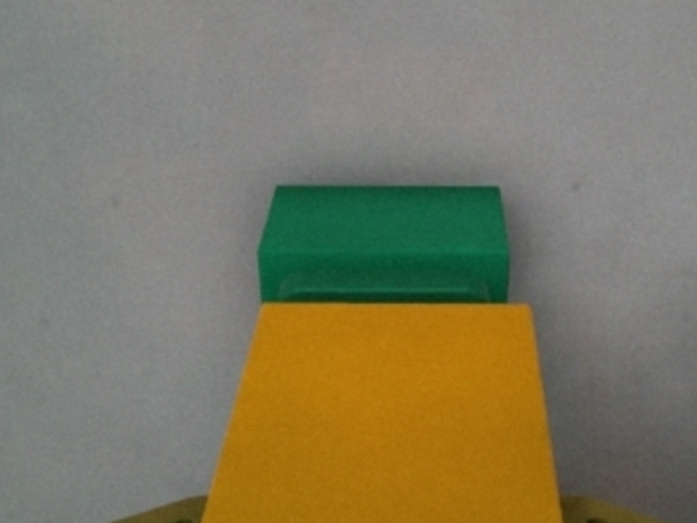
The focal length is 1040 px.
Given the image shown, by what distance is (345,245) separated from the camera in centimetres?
13.3

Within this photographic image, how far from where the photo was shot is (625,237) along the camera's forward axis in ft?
0.491

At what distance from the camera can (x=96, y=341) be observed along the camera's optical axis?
16.4 centimetres

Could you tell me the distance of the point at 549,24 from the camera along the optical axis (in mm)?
135

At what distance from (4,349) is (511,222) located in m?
0.080

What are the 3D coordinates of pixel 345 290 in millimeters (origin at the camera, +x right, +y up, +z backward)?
(0, -4, -129)

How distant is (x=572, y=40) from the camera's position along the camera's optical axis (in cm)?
13.6

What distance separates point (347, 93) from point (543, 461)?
0.063 m

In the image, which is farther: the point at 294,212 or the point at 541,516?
the point at 294,212

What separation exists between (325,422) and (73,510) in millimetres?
92

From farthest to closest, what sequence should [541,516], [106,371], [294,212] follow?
[106,371] → [294,212] → [541,516]

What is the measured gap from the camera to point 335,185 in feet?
0.487

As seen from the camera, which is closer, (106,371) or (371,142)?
(371,142)

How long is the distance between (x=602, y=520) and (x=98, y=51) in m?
0.088

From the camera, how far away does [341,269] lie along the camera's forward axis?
0.133 meters

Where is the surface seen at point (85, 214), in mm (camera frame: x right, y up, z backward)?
(-38, 7, -153)

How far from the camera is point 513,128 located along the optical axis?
14.2cm

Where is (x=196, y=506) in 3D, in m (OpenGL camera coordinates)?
(-0.015, -0.025, -0.107)

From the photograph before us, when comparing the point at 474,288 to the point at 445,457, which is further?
the point at 474,288

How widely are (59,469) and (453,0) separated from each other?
0.101m

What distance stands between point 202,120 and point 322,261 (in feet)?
0.093

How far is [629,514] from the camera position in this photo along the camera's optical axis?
0.102 meters

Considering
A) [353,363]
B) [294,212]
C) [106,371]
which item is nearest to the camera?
[353,363]
